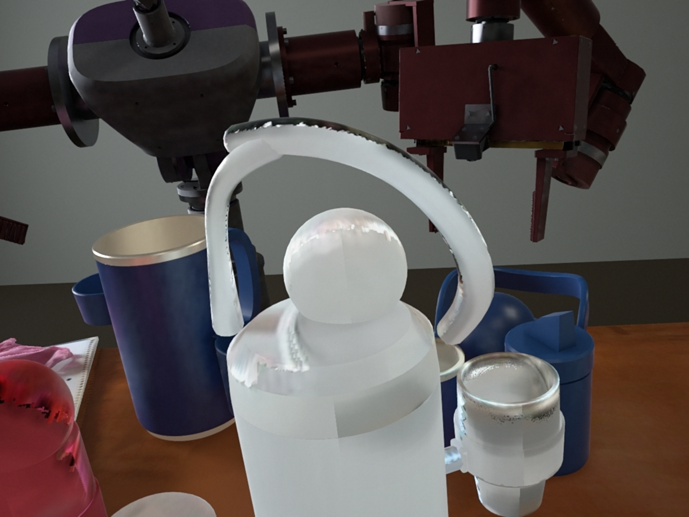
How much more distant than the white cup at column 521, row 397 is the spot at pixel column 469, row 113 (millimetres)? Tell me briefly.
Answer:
105 mm.
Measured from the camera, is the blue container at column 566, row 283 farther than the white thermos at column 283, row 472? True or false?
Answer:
True
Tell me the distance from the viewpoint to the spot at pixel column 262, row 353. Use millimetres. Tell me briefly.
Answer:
About 351 mm from the camera.
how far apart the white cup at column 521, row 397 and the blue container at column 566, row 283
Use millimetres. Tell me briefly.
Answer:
approx 279 mm
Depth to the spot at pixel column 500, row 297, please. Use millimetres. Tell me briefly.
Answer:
Around 628 mm.
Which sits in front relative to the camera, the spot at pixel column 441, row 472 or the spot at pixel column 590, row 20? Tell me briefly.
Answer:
The spot at pixel column 441, row 472 is nearer.
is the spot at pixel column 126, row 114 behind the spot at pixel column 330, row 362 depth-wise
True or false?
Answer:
True
